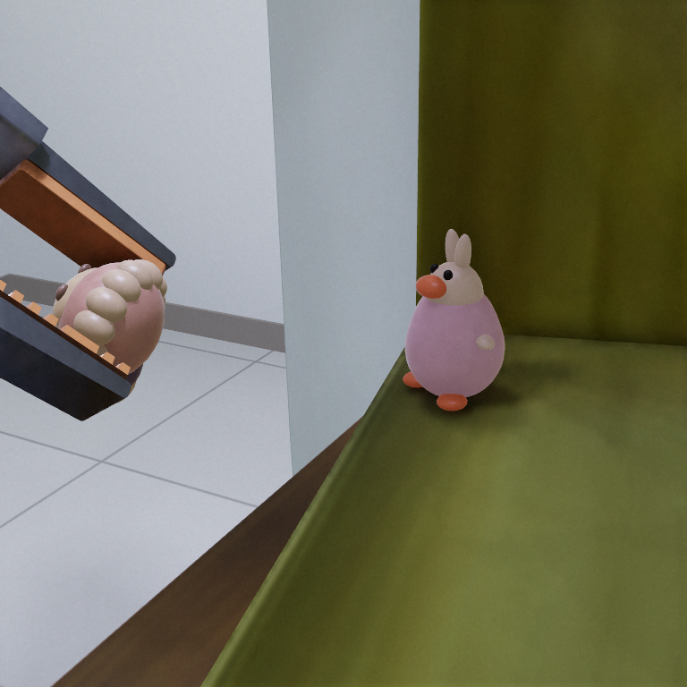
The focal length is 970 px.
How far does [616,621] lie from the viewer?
0.180 m

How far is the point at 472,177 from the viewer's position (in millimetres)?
297

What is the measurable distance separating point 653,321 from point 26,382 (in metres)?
0.190

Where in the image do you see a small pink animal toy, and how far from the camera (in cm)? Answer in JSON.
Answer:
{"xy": [437, 353], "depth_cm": 25.8}

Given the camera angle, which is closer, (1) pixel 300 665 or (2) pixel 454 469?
(1) pixel 300 665

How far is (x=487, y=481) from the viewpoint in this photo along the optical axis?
0.228 meters

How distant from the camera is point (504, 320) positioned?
1.021ft

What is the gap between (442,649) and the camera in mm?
175

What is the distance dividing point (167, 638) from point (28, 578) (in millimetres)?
1396

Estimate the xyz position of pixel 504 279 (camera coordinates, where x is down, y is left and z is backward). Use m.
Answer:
(-0.020, -0.051, -0.306)

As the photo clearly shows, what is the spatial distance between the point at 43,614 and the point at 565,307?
4.942 ft

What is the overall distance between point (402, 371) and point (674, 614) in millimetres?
125

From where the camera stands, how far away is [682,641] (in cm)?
17.3

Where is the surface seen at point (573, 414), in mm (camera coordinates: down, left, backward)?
(19, -62, -258)

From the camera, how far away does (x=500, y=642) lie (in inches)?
6.92

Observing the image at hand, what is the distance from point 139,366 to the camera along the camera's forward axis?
22.2cm

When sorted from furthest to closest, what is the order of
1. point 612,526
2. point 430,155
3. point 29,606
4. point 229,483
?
1. point 229,483
2. point 29,606
3. point 430,155
4. point 612,526

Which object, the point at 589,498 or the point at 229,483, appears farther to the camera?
the point at 229,483
